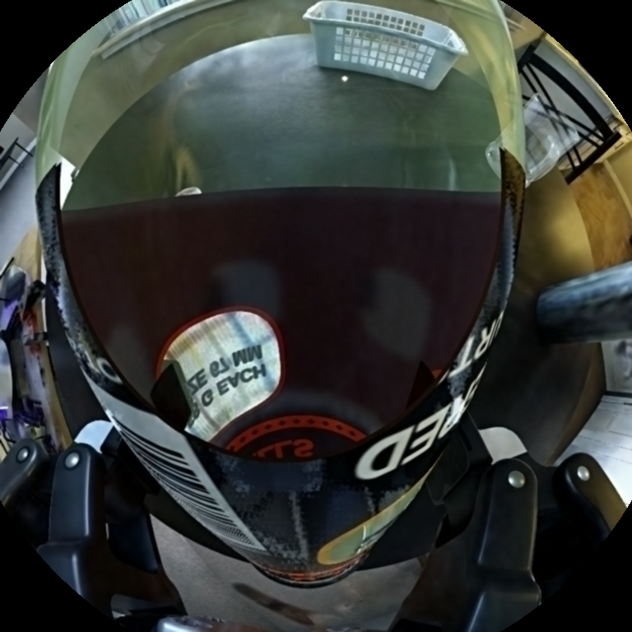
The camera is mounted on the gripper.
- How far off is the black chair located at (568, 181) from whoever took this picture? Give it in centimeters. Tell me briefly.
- In this image, the depth of the black chair located at (568, 181) is roughly 52.6cm.
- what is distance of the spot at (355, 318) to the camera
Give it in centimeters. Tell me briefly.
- The distance between the lens and the spot at (355, 318) is 8.7cm.
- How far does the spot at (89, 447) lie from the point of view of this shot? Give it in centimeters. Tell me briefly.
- The spot at (89, 447) lies at roughly 3.2cm from the camera.
